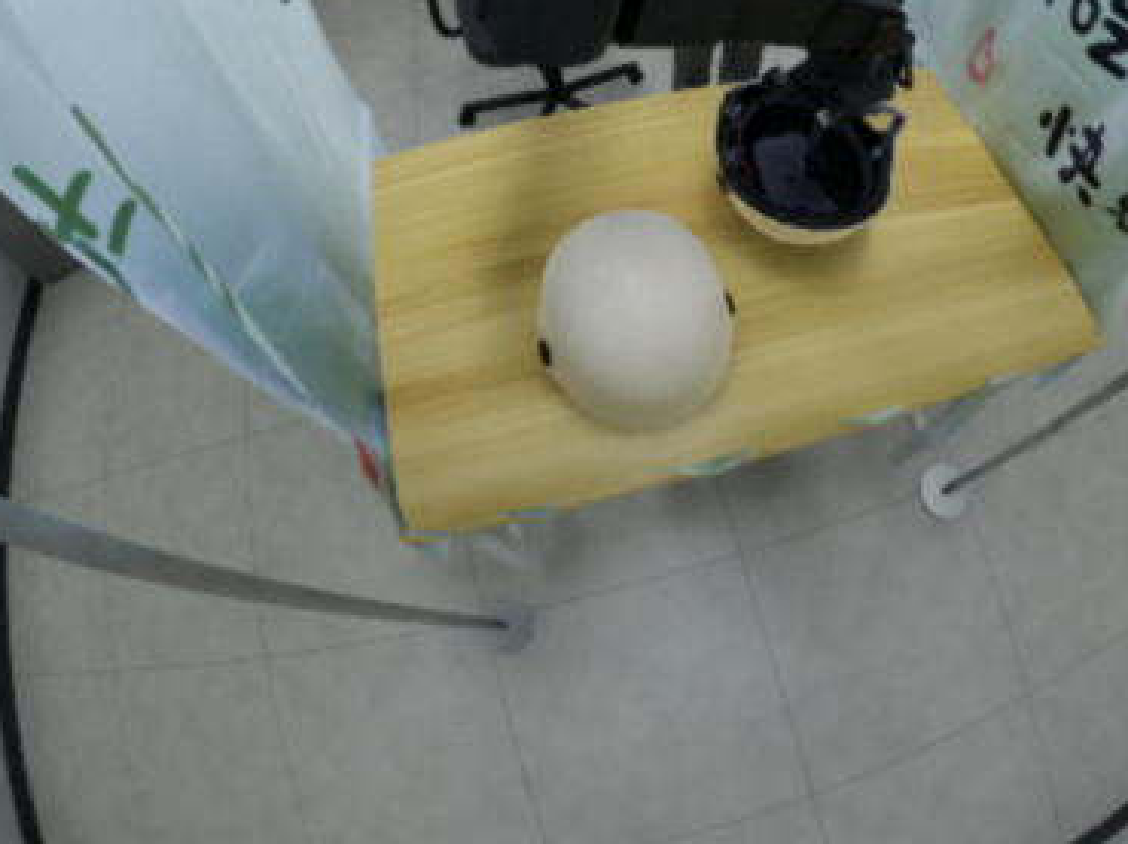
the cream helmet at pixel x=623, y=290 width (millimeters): 208
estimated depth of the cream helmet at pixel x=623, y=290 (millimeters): 611
